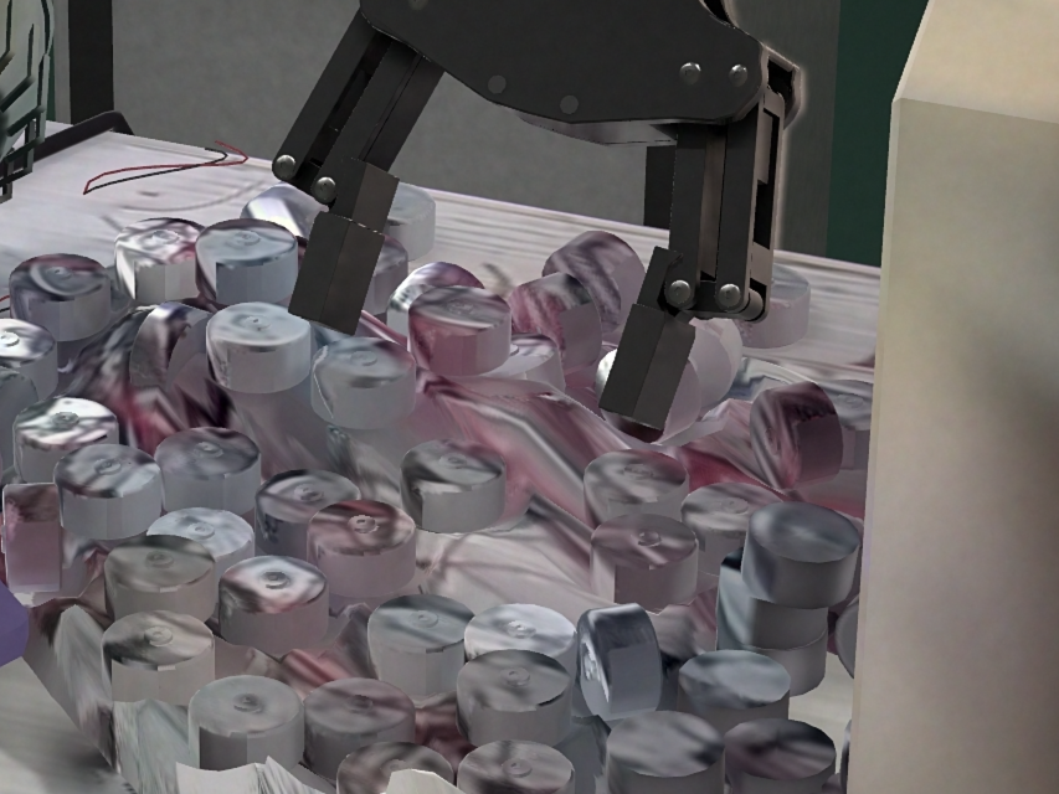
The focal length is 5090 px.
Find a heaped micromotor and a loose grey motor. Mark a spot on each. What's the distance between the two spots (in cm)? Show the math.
Heaped micromotor: pixel (824, 556), depth ~ 108.3 cm
Loose grey motor: pixel (36, 532), depth ~ 111.9 cm
Offset in the image plane ~ 17.0 cm
Depth offset = 111.9 - 108.3 = 3.6 cm
Distance = sqrt(offset in the image plane**2 + depth offset**2) = sqrt(17.0**2 + 3.6**2) = 17.4 cm
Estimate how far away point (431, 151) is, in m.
1.61
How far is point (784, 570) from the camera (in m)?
1.08
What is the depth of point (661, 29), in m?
0.98
